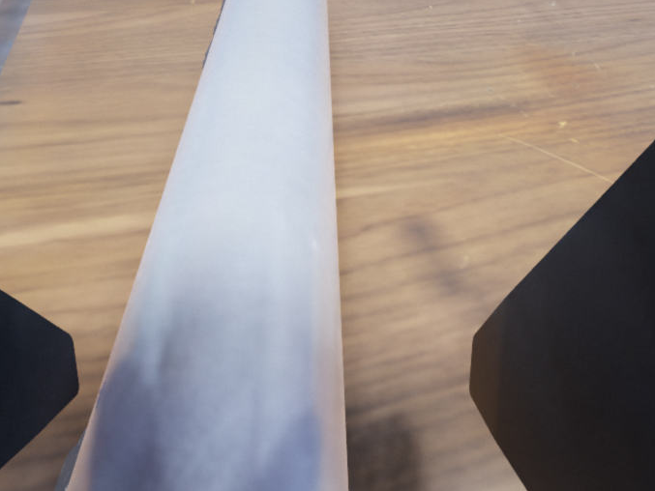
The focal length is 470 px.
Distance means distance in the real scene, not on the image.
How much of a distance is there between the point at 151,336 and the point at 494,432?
5.8 cm

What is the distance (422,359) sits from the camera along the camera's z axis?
12.5cm

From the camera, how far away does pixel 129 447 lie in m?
0.065

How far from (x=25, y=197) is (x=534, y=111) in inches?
8.18

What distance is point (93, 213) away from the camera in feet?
0.510

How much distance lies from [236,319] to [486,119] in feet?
0.548

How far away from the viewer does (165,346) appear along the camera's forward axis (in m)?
0.075

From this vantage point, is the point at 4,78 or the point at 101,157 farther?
the point at 4,78

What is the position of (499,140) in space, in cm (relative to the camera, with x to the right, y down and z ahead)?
(7.2, -4.4, 19.4)

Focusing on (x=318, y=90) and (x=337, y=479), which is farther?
(x=318, y=90)

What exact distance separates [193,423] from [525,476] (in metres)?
0.046

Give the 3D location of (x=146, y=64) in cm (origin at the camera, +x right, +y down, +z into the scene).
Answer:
(-8.6, -8.7, 22.3)

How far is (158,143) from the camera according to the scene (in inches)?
7.17

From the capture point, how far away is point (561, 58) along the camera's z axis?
247 mm

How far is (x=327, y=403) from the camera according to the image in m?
0.079

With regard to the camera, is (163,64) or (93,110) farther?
(163,64)

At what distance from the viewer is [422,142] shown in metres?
0.190
